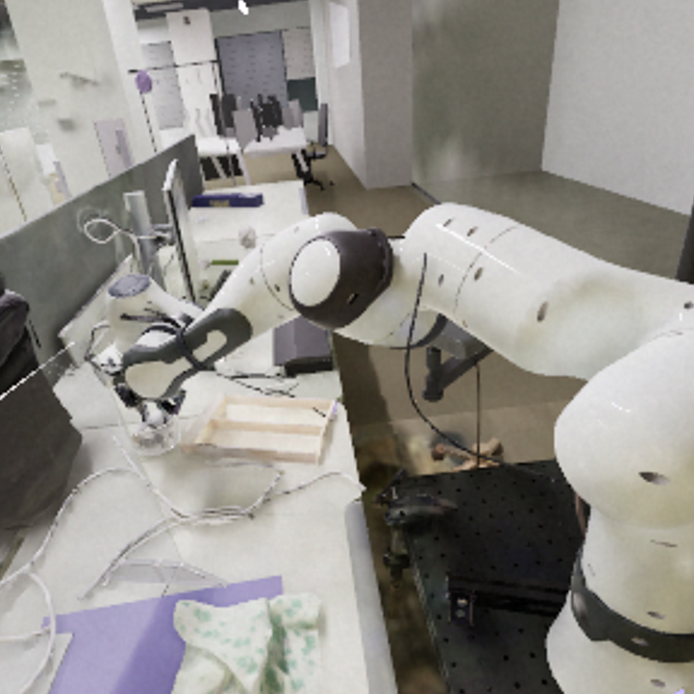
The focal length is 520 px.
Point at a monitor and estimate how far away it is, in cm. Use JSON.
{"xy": [177, 230], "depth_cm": 132.6}
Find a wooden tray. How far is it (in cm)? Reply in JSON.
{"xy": [234, 432], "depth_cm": 111.7}
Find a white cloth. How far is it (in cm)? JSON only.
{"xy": [251, 675], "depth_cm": 58.8}
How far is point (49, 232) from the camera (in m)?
1.46
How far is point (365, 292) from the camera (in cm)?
50.8
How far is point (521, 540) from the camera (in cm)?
72.2
